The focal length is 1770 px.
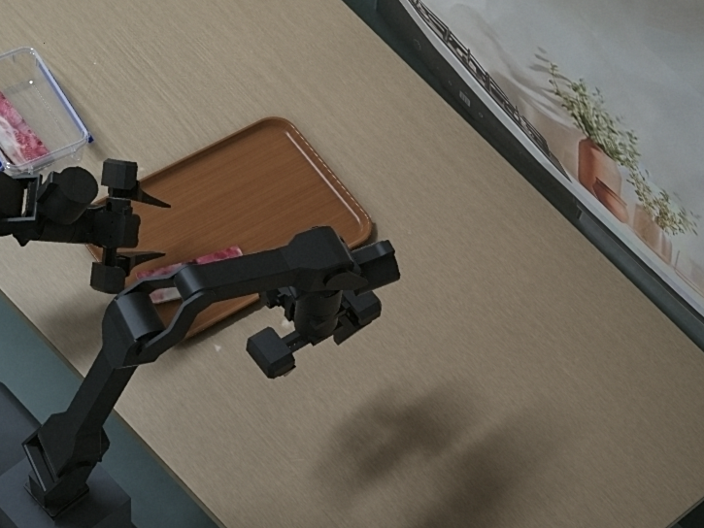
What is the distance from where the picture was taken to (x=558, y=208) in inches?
108.66

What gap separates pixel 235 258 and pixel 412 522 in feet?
1.669

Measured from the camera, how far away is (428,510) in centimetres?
244.2

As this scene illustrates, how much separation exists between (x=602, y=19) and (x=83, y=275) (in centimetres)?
84.4

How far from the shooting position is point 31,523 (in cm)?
237.9

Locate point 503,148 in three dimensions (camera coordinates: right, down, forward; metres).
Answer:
(0.240, -0.182, 2.796)

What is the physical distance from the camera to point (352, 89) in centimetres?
283.0

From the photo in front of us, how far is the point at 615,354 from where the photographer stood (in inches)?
102.66

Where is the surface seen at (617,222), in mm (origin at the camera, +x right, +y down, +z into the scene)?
(390, -61, 2598)

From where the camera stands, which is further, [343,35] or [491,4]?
[343,35]

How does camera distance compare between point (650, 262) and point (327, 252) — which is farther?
point (650, 262)

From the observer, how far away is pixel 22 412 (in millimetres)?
3132

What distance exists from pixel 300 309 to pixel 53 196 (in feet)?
1.204

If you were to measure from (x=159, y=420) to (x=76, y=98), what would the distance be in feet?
1.904

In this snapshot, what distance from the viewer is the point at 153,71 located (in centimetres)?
281.1

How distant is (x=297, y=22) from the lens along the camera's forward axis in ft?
9.495

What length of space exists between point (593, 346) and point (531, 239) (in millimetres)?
202

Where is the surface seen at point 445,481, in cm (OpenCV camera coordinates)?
(13.0, 30.4, 246.8)

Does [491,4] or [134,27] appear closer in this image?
[491,4]

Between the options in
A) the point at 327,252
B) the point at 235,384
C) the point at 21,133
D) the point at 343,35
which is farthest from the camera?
the point at 343,35

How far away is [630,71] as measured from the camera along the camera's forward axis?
2312mm

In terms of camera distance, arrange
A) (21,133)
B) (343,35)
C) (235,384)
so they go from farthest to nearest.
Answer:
(343,35), (21,133), (235,384)

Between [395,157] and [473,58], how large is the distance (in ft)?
0.646
